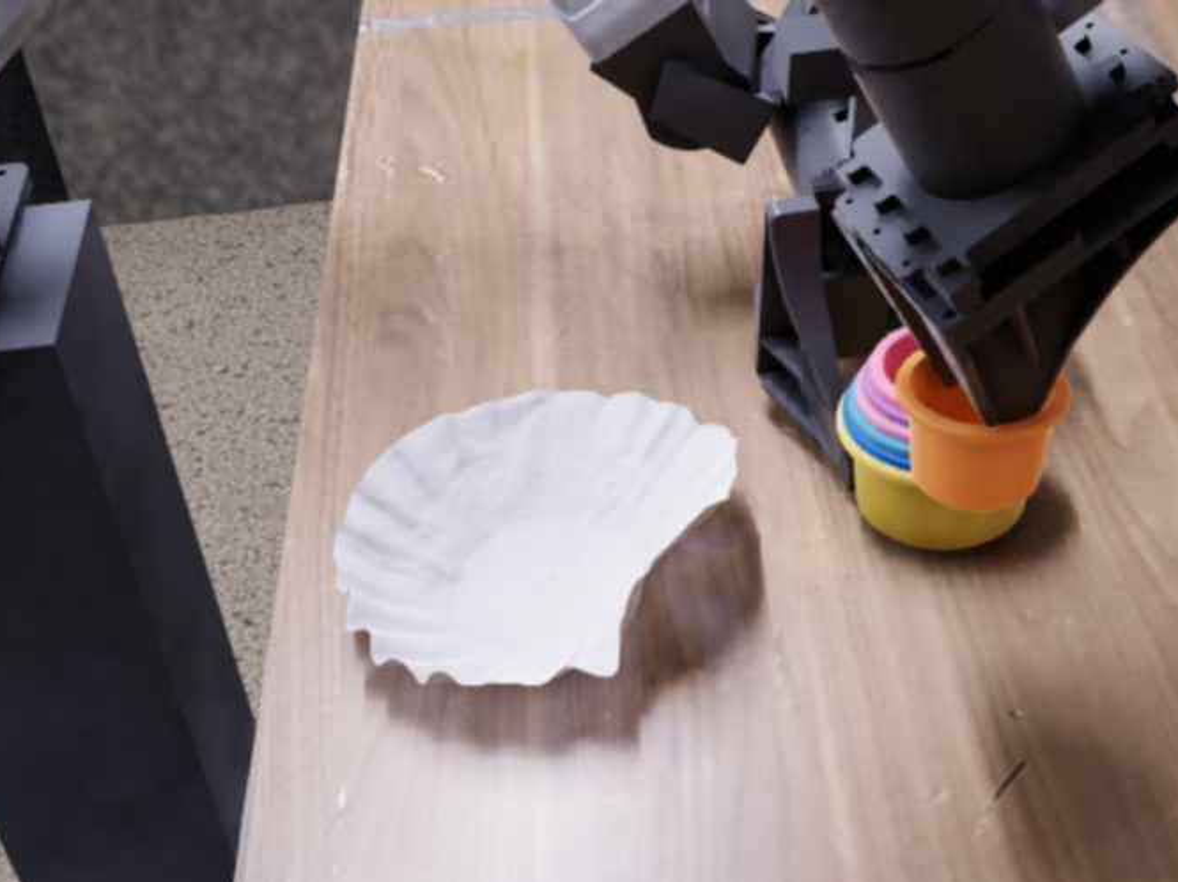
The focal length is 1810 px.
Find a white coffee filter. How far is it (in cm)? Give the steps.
Pixel: (604, 486)
Endpoints: (336, 534), (678, 540)
Size in the image = √((678 - 336)² + (540 - 534)²) = 342 px
Physical size ≈ 13.8 cm
Depth = focal length × physical size / size in the image = 1810 × 13.8 / 342 = 73.0 cm
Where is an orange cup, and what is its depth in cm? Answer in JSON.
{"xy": [955, 440], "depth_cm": 60.8}
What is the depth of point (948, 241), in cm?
53.6
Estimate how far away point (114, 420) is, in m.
1.008
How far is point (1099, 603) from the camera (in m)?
0.715
